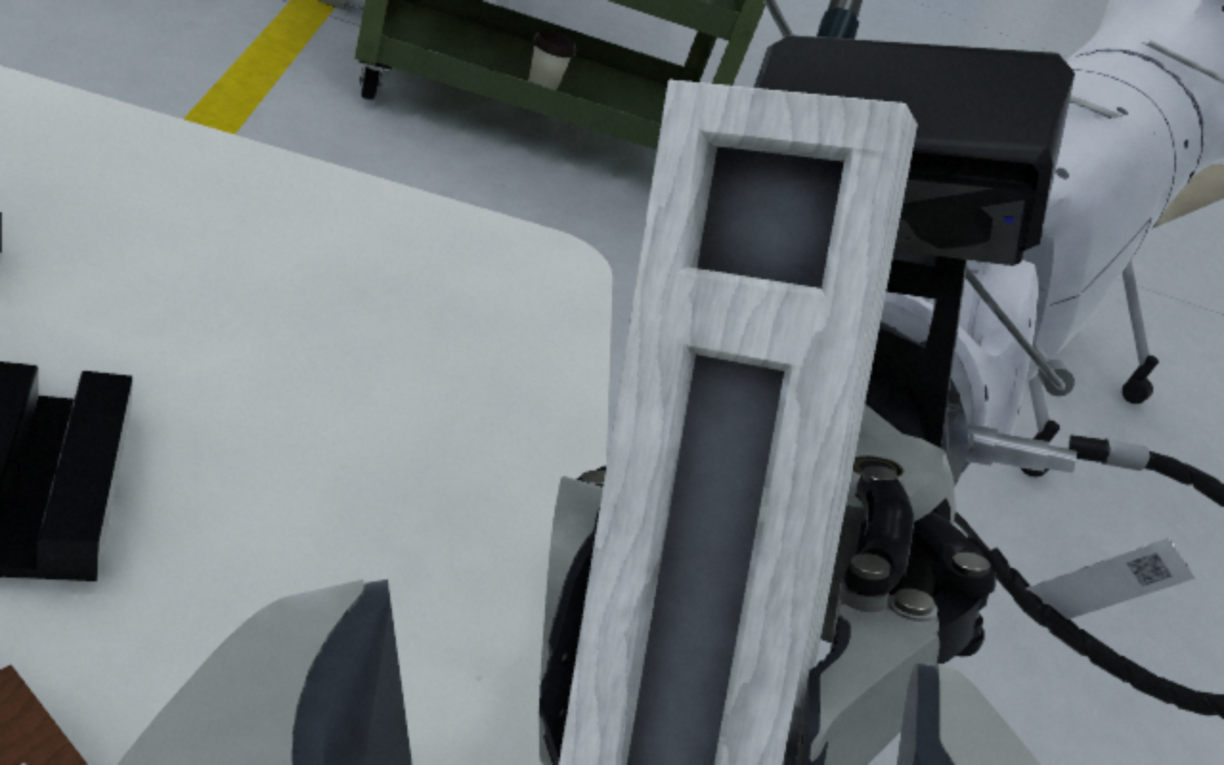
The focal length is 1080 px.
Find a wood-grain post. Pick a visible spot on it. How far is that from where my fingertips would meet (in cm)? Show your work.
Where the fingertips would meet: at (655, 687), depth ≈ 12.6 cm
Wood-grain post: at (746, 524), depth ≈ 19.6 cm
Ahead = object depth - fingertip depth = 19.6 - 12.6 = 7.0 cm
Right of the fingertips ≈ 1.9 cm
Down from the fingertips ≈ -1.0 cm
Total distance = √(ahead² + right² + down²) = √(7.0² + 1.9² + (-1.0)²) = 7.3 cm
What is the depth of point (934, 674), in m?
0.115
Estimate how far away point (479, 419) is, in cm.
58.1
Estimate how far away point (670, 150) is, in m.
0.193
